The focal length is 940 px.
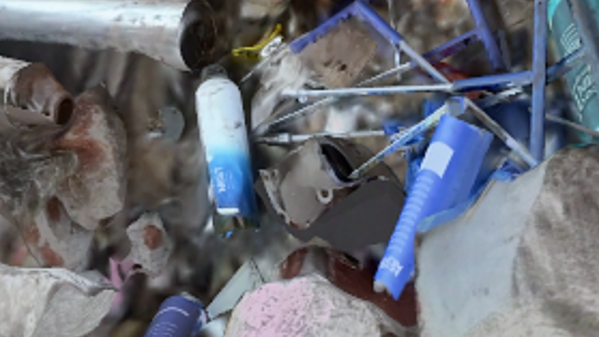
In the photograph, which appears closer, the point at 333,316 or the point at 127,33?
the point at 333,316

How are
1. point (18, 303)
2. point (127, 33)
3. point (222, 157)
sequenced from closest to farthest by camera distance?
point (18, 303) < point (222, 157) < point (127, 33)

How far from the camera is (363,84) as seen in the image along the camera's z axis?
3.682 feet

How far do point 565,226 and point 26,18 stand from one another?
74.7 cm

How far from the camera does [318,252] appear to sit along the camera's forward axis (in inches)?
40.57

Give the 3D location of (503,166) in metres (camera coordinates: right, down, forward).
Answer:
(0.218, -0.002, 1.010)

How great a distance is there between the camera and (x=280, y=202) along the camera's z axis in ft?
3.375

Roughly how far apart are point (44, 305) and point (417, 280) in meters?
0.399

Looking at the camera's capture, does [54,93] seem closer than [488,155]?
No

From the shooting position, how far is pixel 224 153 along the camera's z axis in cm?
111.6

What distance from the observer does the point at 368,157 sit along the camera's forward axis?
1.105 metres

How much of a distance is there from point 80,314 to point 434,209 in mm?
410

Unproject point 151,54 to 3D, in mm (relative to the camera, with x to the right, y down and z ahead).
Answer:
(-184, -140, 1188)

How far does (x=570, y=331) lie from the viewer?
34.31 inches

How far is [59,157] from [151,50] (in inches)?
6.87

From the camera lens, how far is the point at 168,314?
107.8 centimetres

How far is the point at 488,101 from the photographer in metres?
1.040
